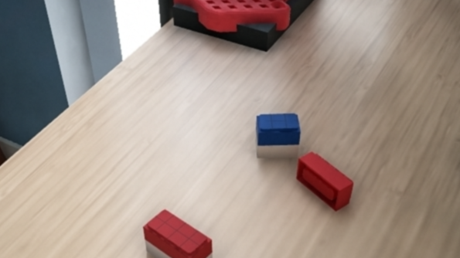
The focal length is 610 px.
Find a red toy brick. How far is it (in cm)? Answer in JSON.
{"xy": [318, 175], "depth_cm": 33.1}
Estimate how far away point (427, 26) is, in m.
0.450
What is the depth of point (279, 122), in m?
0.349
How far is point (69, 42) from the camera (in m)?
1.141
